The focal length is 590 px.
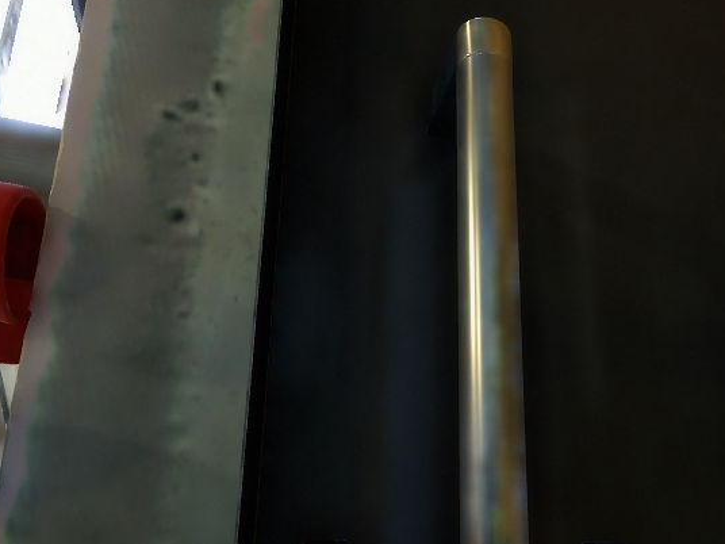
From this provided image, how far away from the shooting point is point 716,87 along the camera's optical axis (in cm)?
17.9

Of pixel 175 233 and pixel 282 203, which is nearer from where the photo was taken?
pixel 175 233

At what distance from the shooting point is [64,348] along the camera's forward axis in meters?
0.102

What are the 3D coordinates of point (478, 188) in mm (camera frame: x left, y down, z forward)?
(-22, -16, 111)

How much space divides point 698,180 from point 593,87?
0.137 feet

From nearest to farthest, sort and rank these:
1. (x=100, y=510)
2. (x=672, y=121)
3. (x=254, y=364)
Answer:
1. (x=100, y=510)
2. (x=254, y=364)
3. (x=672, y=121)

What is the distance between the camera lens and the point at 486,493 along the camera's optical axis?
9.3cm

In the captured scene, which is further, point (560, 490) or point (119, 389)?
point (560, 490)

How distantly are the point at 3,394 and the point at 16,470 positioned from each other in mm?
16

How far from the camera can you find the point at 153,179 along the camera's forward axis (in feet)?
0.374

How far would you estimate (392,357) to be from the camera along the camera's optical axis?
13.2 centimetres

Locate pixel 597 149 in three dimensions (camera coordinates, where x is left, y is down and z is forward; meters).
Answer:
(-0.066, -0.034, 0.161)

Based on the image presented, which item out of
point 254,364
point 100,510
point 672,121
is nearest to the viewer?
point 100,510

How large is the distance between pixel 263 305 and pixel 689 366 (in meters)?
0.112

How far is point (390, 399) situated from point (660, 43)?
0.141 metres

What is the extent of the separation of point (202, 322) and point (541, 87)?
11.4 centimetres

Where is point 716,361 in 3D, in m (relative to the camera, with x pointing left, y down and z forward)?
(-0.096, 0.024, 0.148)

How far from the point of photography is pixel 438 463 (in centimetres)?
12.6

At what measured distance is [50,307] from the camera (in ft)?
0.341

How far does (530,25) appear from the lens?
170 millimetres

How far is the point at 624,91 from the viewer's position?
170 mm
